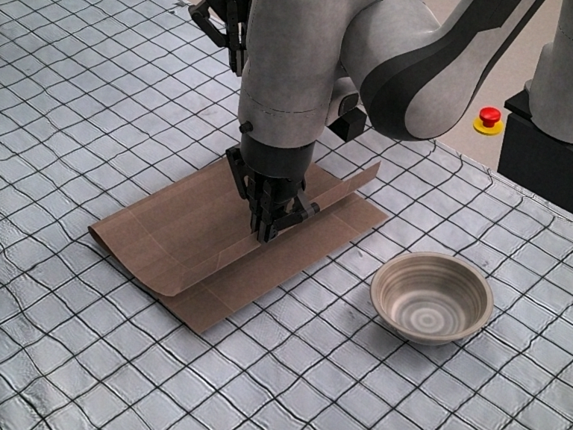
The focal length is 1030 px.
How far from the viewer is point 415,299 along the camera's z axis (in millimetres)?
1166

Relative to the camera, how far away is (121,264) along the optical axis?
1.19 m

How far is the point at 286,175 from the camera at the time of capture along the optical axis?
1.03 metres

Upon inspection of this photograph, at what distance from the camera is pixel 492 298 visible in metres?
1.11

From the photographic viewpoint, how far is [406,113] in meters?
0.89

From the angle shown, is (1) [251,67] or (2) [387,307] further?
(2) [387,307]

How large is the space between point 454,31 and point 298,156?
219mm

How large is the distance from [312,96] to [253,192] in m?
0.17

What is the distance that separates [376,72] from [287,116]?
0.11 m

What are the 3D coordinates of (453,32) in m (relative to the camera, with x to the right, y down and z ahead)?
(0.141, -0.154, 0.872)

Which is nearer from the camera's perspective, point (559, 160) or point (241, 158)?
point (241, 158)

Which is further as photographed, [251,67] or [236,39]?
[236,39]

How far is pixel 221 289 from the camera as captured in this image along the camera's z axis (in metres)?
1.17

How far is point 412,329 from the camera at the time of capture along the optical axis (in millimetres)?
1133

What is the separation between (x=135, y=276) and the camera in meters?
1.18

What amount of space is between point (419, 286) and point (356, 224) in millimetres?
130

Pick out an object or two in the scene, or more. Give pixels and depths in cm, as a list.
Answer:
- striped beige bowl [431,306]: 115.9 cm

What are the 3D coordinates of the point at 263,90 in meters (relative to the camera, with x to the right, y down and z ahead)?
(-0.021, -0.115, 0.956)
